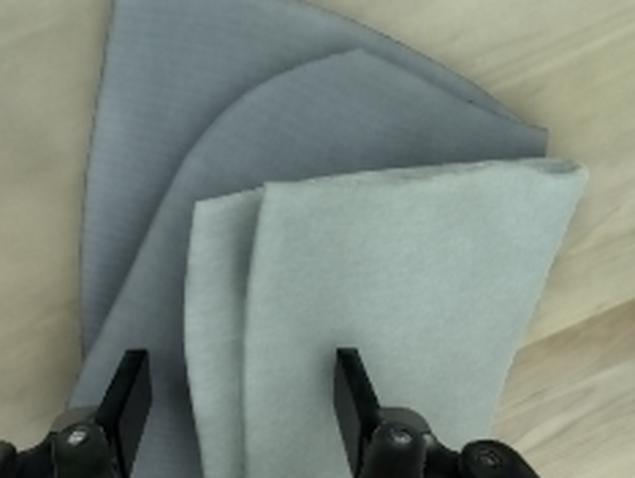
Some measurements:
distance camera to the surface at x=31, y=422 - 178 mm
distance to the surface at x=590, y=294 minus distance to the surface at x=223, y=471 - 111 mm
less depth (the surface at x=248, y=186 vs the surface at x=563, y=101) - the surface at x=248, y=186
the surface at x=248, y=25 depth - 148 mm
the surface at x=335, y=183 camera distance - 124 mm
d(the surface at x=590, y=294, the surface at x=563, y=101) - 100 mm
